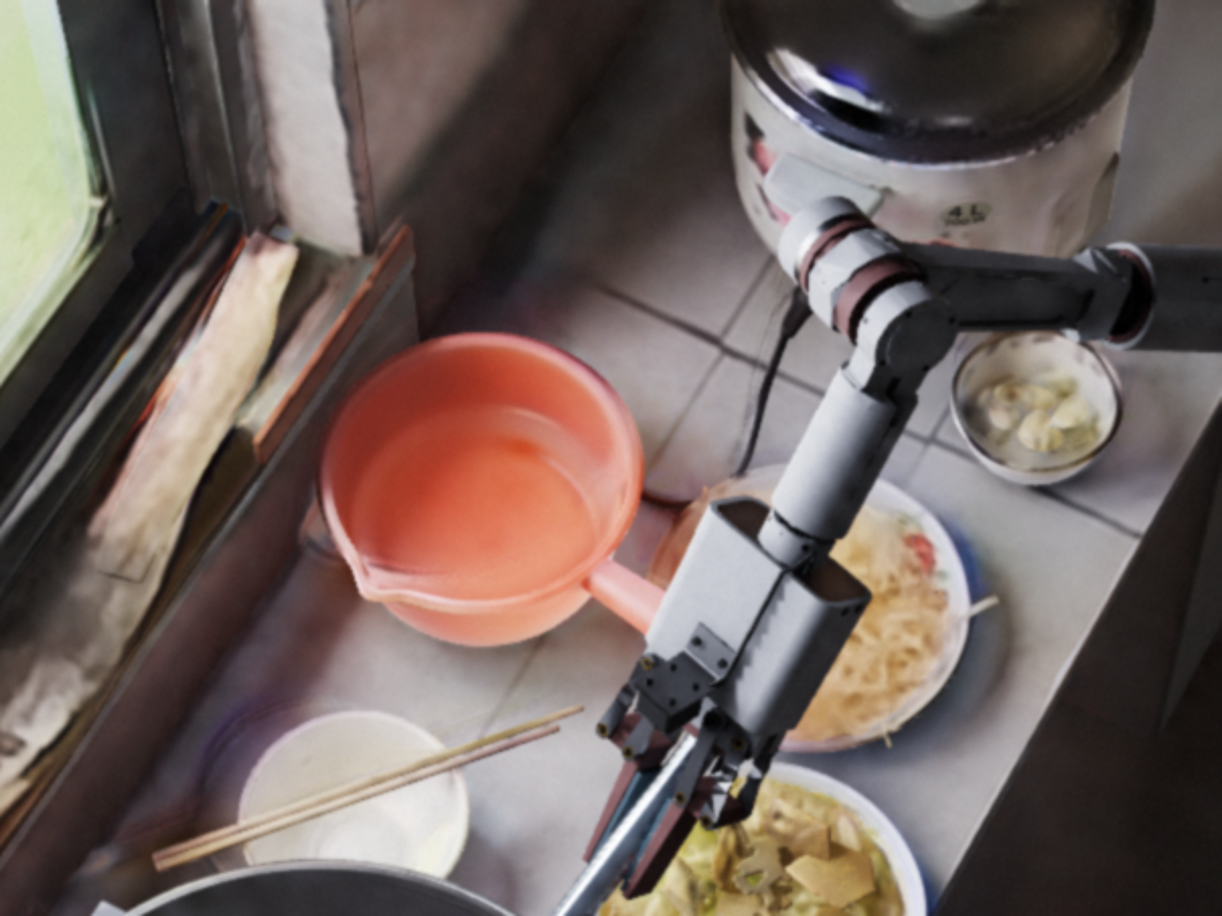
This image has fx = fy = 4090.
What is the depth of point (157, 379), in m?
2.307
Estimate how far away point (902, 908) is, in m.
2.261
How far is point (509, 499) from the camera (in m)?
2.422
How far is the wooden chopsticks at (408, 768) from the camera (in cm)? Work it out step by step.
Physical size: about 25.5 cm
Edge pixels: (152, 858), (583, 708)
Size in pixels = sqrt((583 - 152)^2 + (858 - 708)^2) = 456 px
Distance from the camera = focal length * physical size / size in pixels = 4090 * 25.5 / 456 = 228.7 cm
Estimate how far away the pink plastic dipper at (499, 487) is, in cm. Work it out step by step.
Physical size: about 18.4 cm
Edge pixels: (318, 500), (642, 478)
Size in pixels = sqrt((642 - 318)^2 + (500 - 478)^2) = 325 px
Distance from the camera = focal length * physical size / size in pixels = 4090 * 18.4 / 325 = 231.6 cm
